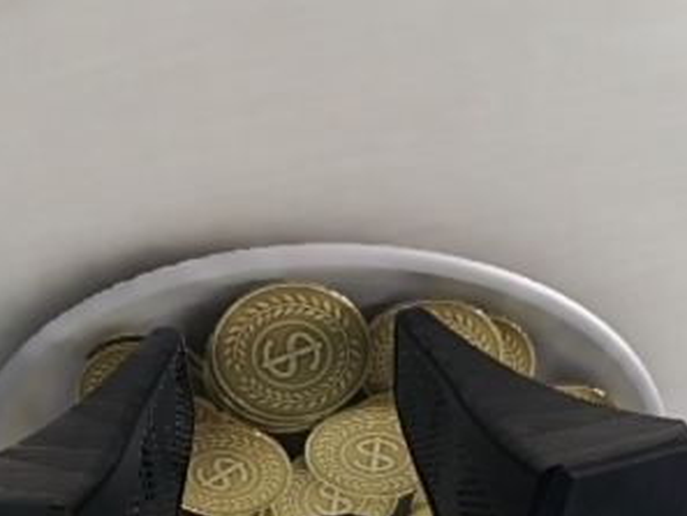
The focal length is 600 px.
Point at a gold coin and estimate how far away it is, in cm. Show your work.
Location: (281, 327)
Edge pixels: (211, 350), (372, 350)
Apparent size = 372 − 211 = 161 px
Real size ≈ 3.4 cm
Distance = focal length × real size / apparent size = 600 × 3.4 / 161 = 12.7 cm
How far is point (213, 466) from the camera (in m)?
0.136
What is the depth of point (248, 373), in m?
0.126
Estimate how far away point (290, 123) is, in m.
0.120
